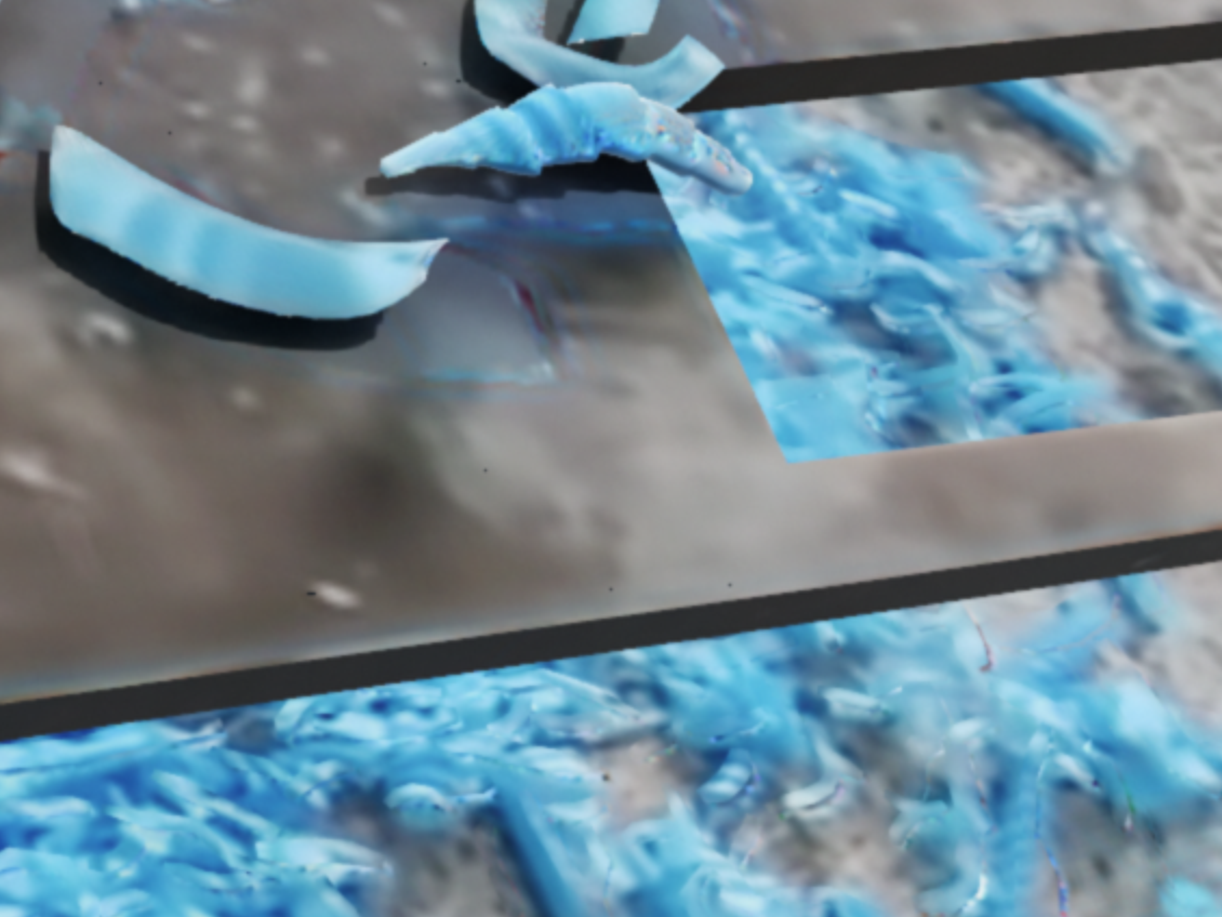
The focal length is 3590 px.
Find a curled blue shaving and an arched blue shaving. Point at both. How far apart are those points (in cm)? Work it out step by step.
Curled blue shaving: at (520, 20), depth ≈ 45.4 cm
Arched blue shaving: at (230, 251), depth ≈ 41.6 cm
Offset in the image plane ≈ 4.5 cm
Depth offset = 45.4 - 41.6 = 3.8 cm
Straight-line distance = sqrt(offset in the image plane^2 + depth offset^2) = sqrt(4.5^2 + 3.8^2) = 5.9 cm
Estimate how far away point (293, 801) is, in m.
0.98
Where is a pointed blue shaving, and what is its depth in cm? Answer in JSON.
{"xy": [593, 133], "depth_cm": 43.7}
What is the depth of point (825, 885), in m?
1.02
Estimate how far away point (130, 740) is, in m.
0.97
